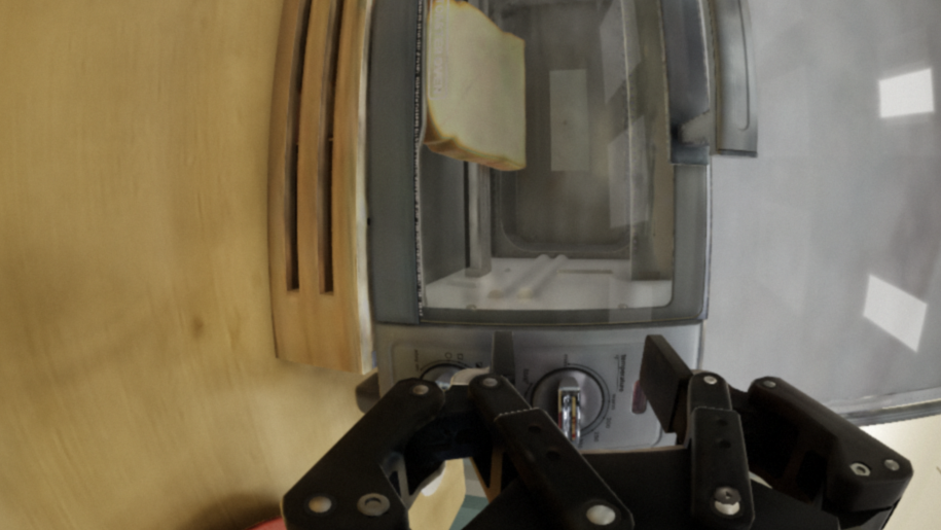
- fingertip distance (the surface at [702, 43]): 17.4 cm
- tool-frame up/down offset to the surface at [259, 25]: up 15.7 cm
- claw tip to the surface at [242, 303] distance: 18.0 cm
- lateral gap from the fingertips to the surface at [259, 25]: left 17.1 cm
